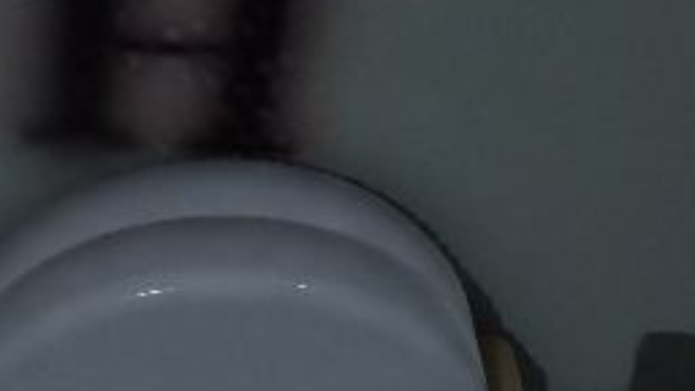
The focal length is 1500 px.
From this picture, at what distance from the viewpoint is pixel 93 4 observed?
0.121 m

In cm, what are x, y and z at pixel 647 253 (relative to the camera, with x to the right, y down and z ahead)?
(2.8, 0.5, 14.7)

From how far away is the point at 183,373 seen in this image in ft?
0.415

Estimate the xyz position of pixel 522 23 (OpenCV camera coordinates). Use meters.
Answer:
(0.015, -0.015, 0.127)

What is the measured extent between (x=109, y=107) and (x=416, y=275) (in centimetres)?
3.0

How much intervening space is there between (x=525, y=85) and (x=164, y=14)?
3.2cm

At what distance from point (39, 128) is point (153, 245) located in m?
0.016

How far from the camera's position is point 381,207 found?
0.136 m

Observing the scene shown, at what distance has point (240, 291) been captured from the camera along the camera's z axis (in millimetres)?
122

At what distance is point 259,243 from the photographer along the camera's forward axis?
12.4 cm

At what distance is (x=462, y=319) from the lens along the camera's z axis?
5.43 inches

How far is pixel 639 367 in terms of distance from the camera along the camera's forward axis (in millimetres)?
157

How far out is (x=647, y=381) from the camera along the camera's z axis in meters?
0.159
